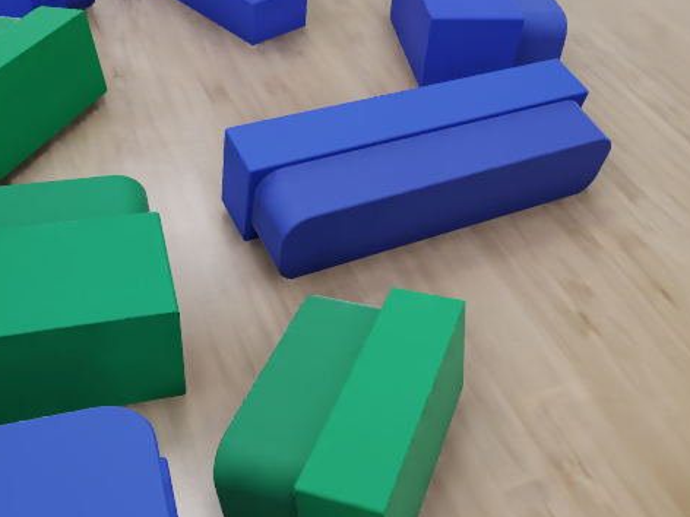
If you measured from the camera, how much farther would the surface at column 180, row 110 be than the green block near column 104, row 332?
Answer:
around 123 mm
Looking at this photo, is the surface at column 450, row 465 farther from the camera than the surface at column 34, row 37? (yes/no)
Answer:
no
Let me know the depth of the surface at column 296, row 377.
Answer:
around 186 mm
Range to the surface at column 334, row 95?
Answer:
around 331 mm
